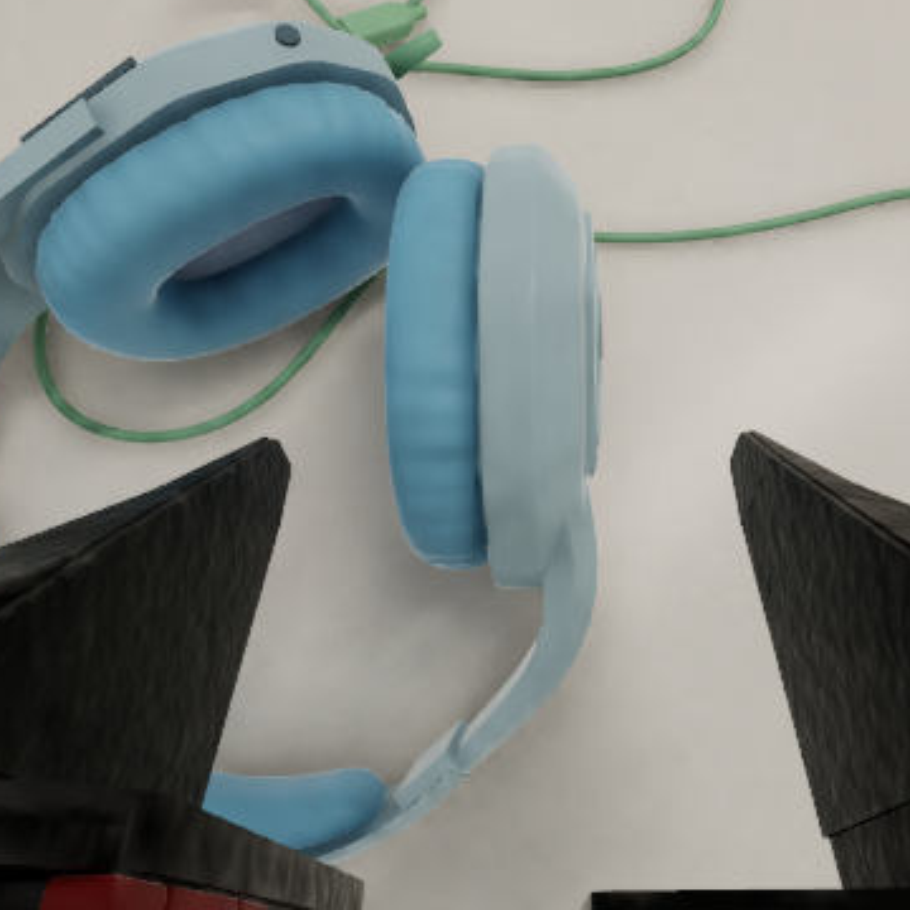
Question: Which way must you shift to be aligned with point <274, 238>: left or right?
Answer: Left

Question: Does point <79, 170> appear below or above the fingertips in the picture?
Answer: Above

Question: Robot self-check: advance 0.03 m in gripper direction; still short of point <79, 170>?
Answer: Yes

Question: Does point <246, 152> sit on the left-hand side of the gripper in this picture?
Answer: Yes

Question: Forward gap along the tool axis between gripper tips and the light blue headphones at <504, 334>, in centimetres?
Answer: 1.9 cm

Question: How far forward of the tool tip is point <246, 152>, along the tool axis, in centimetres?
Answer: 5.9 cm

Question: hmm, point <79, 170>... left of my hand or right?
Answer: Left

